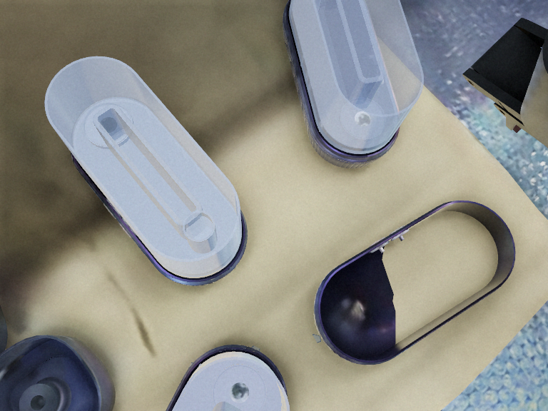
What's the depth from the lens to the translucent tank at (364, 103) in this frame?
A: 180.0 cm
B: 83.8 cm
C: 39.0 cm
C
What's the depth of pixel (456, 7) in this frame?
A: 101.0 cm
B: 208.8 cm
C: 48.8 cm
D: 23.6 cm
C
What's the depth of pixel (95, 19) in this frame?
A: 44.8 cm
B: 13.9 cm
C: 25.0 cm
A
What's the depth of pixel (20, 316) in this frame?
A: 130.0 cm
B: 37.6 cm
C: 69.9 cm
B
